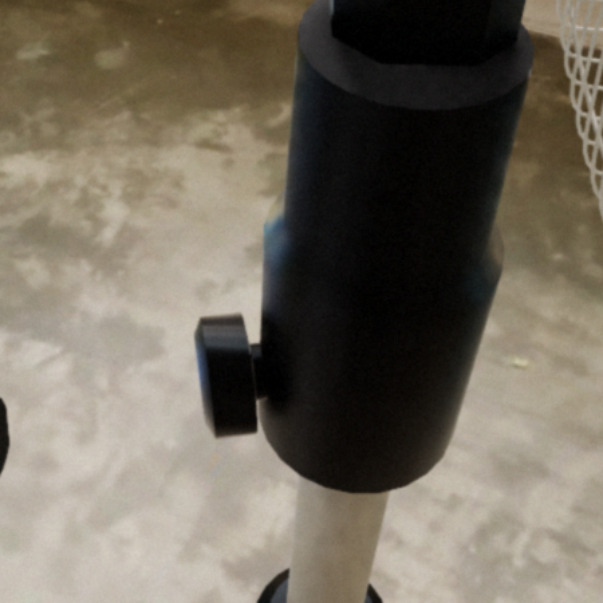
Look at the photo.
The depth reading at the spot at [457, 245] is 182 millimeters.
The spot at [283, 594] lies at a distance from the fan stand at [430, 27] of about 256 millimeters.
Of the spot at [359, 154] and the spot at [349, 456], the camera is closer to the spot at [359, 154].
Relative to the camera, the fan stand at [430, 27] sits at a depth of 157 millimeters.
